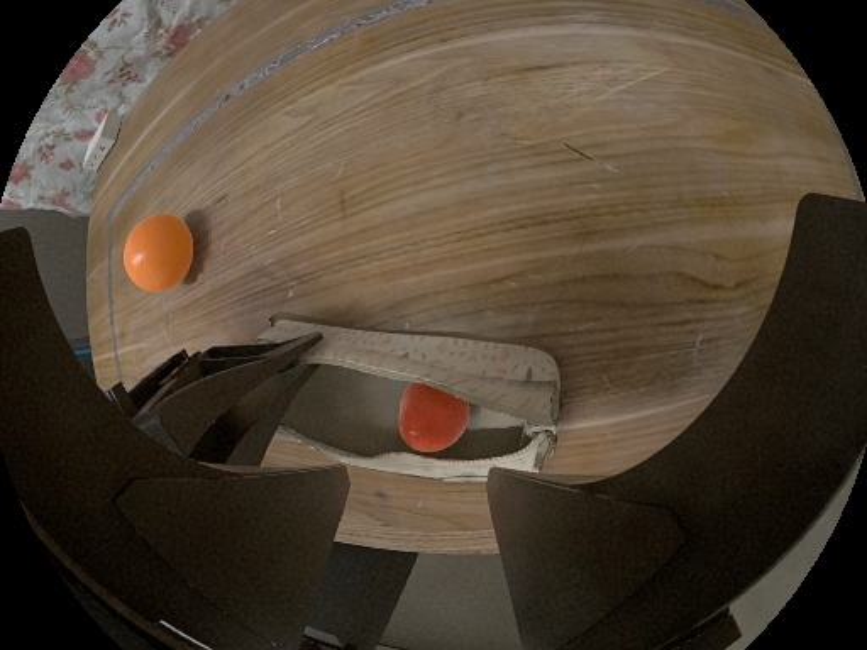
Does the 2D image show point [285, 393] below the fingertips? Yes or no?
No.
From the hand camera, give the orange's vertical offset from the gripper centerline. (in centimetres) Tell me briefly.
Looks like 8.8 centimetres up.
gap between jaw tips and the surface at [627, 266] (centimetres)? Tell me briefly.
16.1 centimetres.
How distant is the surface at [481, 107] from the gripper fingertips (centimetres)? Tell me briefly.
21.3 centimetres in a straight line.
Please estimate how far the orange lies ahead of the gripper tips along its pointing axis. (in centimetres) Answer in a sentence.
I'd say 12.6 centimetres.
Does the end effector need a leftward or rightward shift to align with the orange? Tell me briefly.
Left!
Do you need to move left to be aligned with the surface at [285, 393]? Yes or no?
Yes
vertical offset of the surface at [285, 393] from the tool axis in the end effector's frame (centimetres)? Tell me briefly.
A correction of 0.4 centimetres up.
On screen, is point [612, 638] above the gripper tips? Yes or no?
No.
